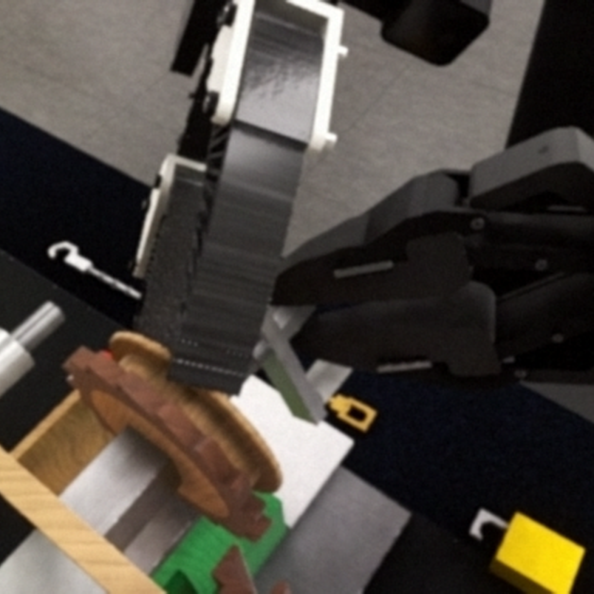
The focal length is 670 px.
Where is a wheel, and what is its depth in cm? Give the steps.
Pixel: (232, 469)
Endpoints: (100, 351), (266, 507)
Span in the image = √((266 - 100)² + (507 - 351)²) = 228 px
Physical span ≈ 7.6 cm
Depth = focal length · physical span / span in the image = 670 · 7.6 / 228 = 22.3 cm
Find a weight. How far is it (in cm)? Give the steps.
Pixel: (545, 571)
Endpoints: (507, 581), (539, 524)
Span in the image = √((539 - 507)² + (581 - 524)²) = 65 px
Physical span ≈ 4.1 cm
Depth = focal length · physical span / span in the image = 670 · 4.1 / 65 = 42.3 cm
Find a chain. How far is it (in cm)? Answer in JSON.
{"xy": [73, 260], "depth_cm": 61.1}
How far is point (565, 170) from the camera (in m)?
0.200
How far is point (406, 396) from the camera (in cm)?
51.6
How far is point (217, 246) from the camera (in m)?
0.207
